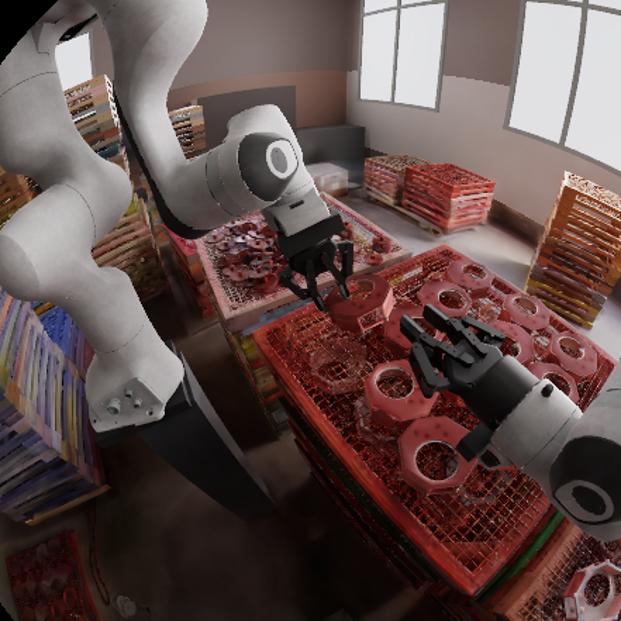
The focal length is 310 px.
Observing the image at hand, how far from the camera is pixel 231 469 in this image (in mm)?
724

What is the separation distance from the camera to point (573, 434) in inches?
5.77

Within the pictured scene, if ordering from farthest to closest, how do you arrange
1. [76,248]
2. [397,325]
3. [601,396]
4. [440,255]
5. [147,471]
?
[147,471] > [440,255] > [397,325] > [76,248] > [601,396]

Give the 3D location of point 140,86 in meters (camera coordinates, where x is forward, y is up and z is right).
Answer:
(0.246, 0.242, -0.196)

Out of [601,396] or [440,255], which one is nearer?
[601,396]

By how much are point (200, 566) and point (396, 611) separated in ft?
2.455

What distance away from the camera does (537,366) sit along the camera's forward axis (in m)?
0.454

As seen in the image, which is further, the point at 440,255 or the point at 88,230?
the point at 440,255

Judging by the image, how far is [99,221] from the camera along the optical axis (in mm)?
339

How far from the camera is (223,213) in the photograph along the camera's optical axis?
34.7cm

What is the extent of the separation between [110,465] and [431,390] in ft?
5.233

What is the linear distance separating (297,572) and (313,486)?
0.361 meters

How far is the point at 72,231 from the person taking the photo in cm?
29.1

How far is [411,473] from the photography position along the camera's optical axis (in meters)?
0.357

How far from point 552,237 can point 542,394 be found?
1909 mm

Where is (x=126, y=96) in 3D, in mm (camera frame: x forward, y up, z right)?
(252, 237, -216)

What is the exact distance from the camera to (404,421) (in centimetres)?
43.0

